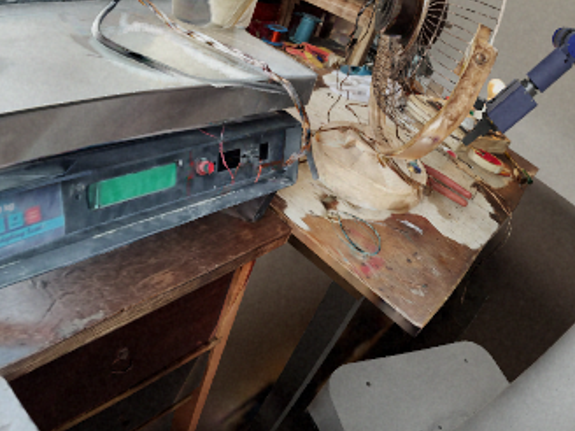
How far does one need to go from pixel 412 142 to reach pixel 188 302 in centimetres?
35.2

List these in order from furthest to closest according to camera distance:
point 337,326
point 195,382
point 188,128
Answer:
point 195,382 → point 337,326 → point 188,128

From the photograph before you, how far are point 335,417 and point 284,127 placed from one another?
26.45 inches

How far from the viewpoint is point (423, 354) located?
1070 millimetres

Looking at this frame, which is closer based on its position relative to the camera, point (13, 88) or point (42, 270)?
point (13, 88)

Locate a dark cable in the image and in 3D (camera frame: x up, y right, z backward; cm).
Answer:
(118, 46), at (14.5, -14.7, -34.2)

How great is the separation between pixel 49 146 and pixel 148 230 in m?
0.132

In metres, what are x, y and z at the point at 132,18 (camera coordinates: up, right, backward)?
(0.220, -0.176, -0.441)

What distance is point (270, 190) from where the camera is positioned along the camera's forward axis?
1.616 ft

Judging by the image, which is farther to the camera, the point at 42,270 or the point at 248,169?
the point at 248,169

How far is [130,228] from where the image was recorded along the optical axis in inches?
14.85

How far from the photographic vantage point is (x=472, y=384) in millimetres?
1029

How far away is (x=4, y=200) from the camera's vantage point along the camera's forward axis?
284 mm

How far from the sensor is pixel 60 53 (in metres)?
0.321

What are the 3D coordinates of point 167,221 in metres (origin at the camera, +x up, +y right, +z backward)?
(-0.006, -0.112, -0.400)

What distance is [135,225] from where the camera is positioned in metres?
0.383

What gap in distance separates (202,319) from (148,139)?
0.325 metres

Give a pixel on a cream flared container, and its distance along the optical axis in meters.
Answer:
[207,4], 0.456 meters

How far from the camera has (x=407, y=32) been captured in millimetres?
570
